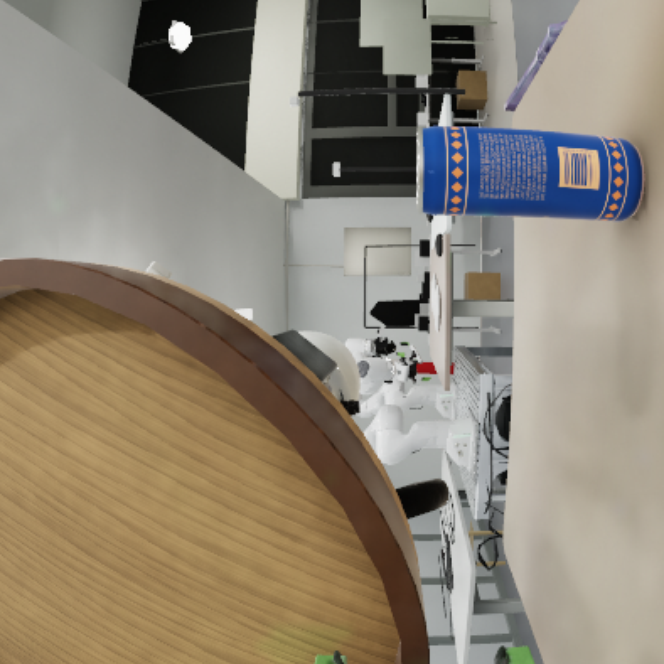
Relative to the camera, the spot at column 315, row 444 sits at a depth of 8.6 cm.
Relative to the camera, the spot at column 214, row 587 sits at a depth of 11.2 cm.
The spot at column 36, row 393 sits 11.3 cm from the camera.
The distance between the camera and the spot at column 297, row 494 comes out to 10.8 cm.
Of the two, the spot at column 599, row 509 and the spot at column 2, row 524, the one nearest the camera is the spot at column 2, row 524.
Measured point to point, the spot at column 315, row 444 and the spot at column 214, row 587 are 5.7 cm apart.
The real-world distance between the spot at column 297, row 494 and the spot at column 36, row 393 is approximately 7.0 cm.
